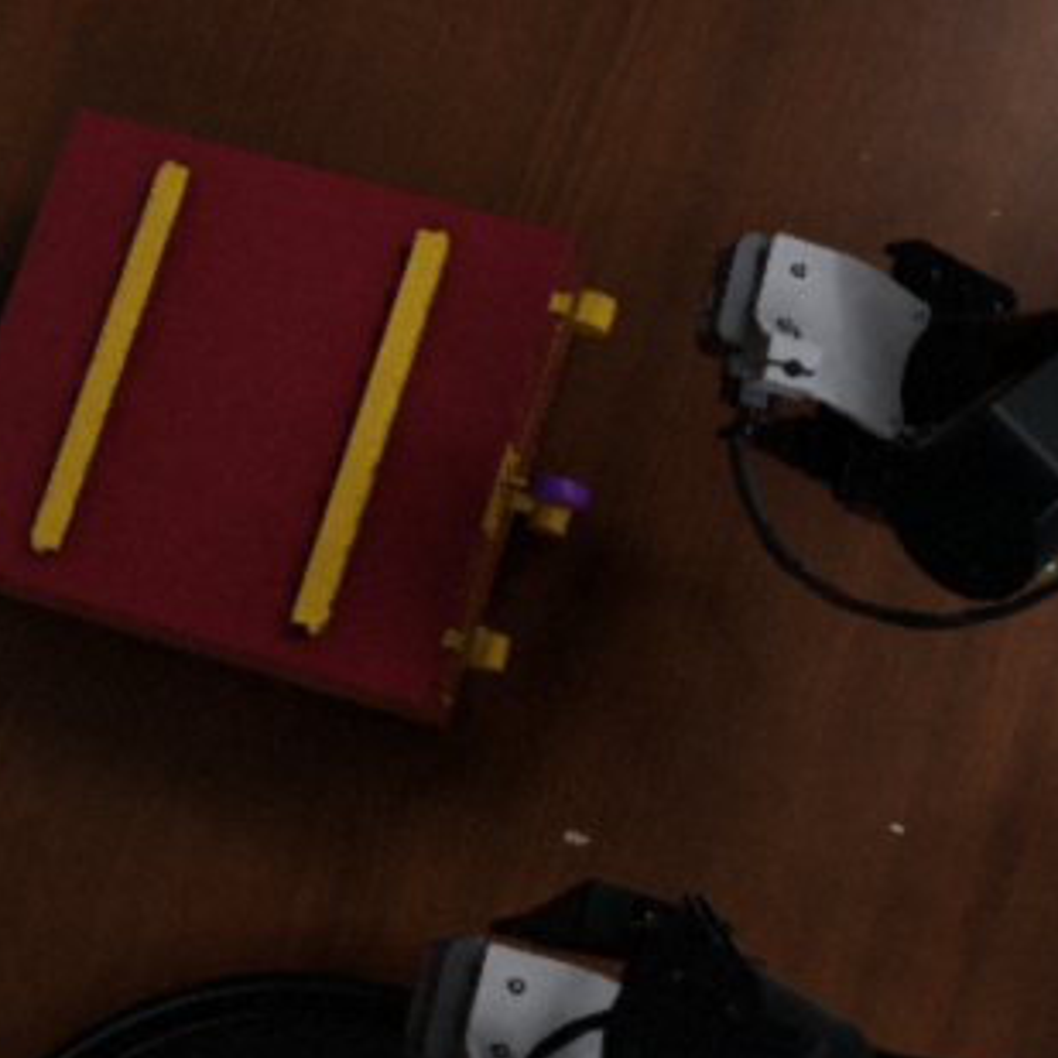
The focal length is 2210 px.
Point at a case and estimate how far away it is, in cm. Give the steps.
Location: (203, 467)
Opposite edges: (206, 657), (352, 178)
Size in pixels = sqrt((352 - 206)^2 + (657 - 178)^2) = 501 px
Physical size: about 21.6 cm
Depth = focal length * physical size / size in pixels = 2210 * 21.6 / 501 = 95.3 cm
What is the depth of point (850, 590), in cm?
97.7
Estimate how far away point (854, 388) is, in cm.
78.4
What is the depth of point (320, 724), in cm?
99.9
